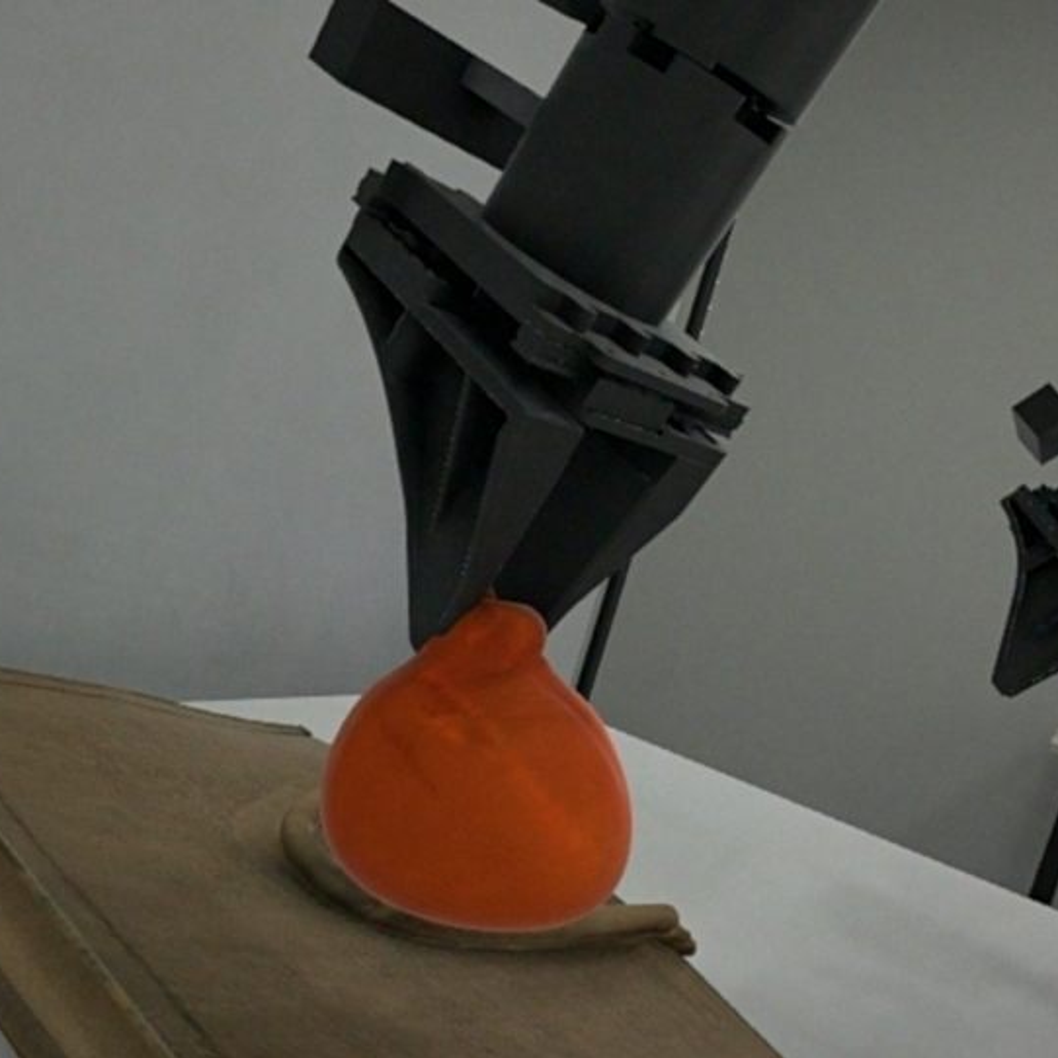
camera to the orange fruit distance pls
about 9.6 inches
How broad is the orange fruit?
about 2.9 inches
